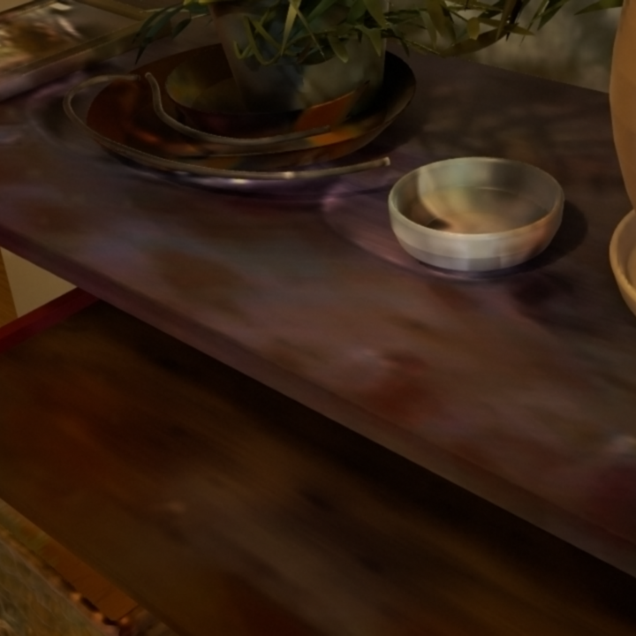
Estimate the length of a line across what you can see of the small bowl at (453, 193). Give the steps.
Actual span ≈ 8.7 cm
Edge pixels: (389, 214), (562, 214)
Apparent span = 562 − 389 = 173 px
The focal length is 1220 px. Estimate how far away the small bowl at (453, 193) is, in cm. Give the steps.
Depth = focal length × actual span ÷ apparent span = 1220 × 8.7 ÷ 173 = 61.4 cm
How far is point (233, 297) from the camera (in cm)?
63.1
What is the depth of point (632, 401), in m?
0.52
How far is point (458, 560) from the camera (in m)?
0.88
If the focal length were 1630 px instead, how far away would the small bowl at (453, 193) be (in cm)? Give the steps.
Depth = focal length × actual span ÷ apparent span = 1630 × 8.7 ÷ 173 = 82.0 cm
